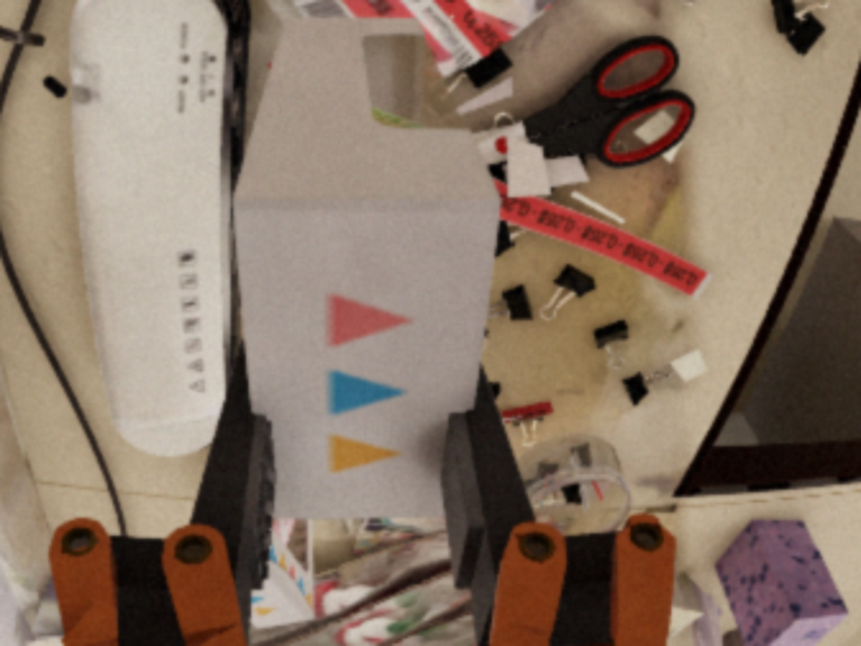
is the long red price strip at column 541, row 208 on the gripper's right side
yes
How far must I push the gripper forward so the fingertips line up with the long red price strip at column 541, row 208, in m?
0.256
